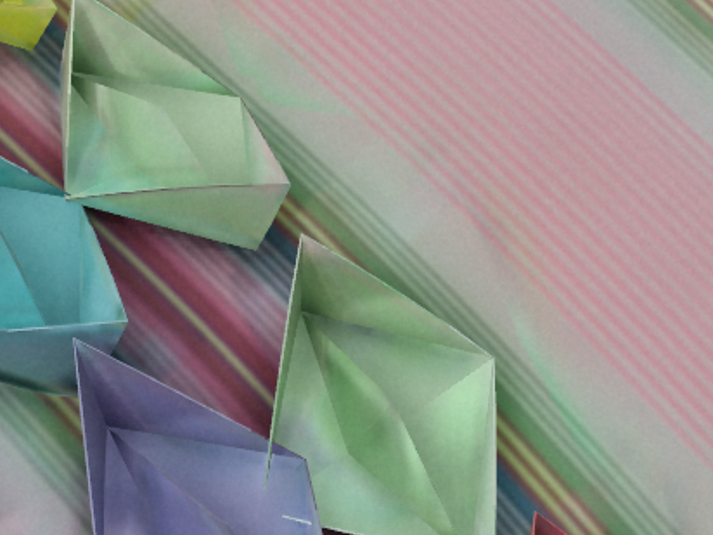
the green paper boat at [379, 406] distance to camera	305 millimetres
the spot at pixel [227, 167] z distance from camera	341 millimetres
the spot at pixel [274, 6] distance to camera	365 millimetres
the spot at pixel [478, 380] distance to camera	324 millimetres
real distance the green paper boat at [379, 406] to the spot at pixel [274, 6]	103 millimetres
